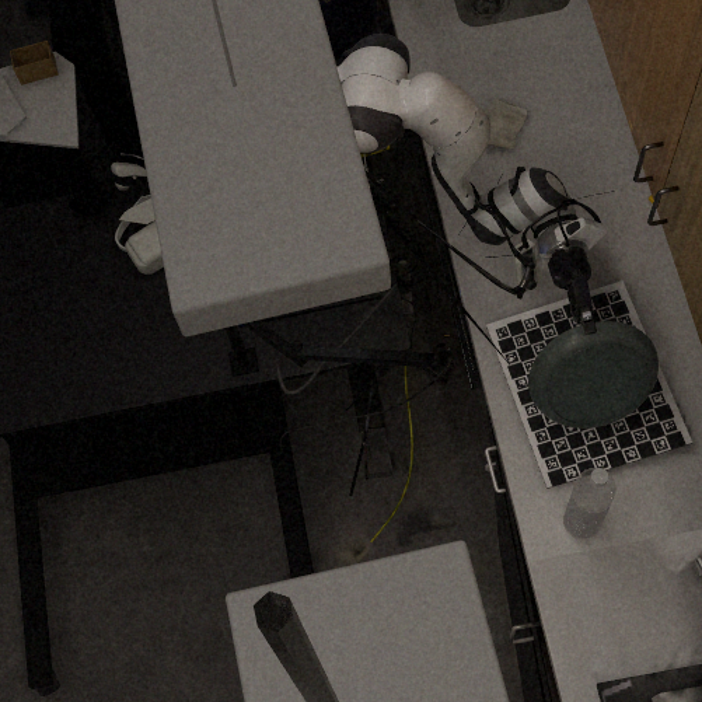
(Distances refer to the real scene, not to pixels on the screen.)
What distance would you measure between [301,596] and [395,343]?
1.83 meters

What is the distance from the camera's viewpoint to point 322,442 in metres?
3.44

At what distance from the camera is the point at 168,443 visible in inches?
128.33

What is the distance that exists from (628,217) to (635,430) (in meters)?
0.50

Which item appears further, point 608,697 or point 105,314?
point 105,314

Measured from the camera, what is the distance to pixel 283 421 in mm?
3362

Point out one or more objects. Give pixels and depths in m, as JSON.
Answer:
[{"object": "water bottle", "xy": [583, 520], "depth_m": 2.279}, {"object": "plate", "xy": [604, 370], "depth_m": 2.336}]

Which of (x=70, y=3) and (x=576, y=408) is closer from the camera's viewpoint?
(x=576, y=408)

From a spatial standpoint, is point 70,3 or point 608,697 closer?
point 608,697

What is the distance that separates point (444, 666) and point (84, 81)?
2.74 meters

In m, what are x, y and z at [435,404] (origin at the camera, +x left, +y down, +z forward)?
(-0.235, 0.150, 3.463)

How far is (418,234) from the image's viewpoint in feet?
12.10

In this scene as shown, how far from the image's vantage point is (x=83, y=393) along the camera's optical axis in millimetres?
2685

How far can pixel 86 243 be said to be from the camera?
2.84 meters

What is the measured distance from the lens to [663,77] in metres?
1.95

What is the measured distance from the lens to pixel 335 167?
101.1cm

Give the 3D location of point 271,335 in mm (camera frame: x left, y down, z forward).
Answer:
(154, -30, 2360)

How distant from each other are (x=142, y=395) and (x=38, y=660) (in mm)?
911
